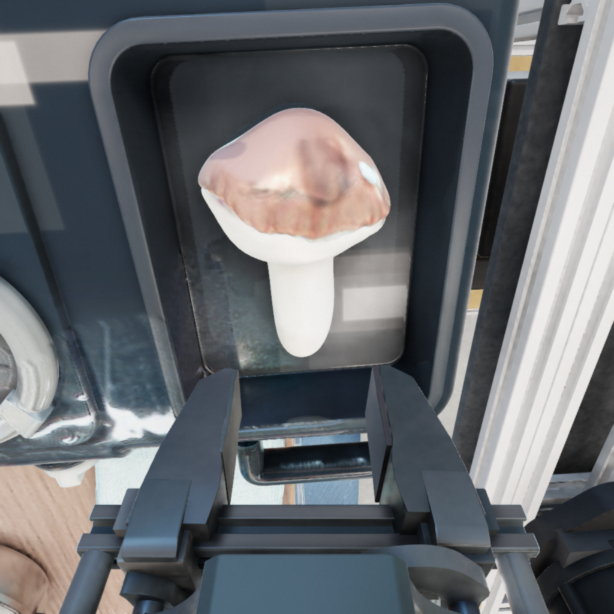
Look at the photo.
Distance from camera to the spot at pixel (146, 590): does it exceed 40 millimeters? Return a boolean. true
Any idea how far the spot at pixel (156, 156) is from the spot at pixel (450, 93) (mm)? roughly 92 millimeters
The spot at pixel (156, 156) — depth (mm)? roughly 135 millimeters
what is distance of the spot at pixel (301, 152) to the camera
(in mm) roughly 105 millimeters
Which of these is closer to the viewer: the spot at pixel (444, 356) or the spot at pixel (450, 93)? the spot at pixel (450, 93)
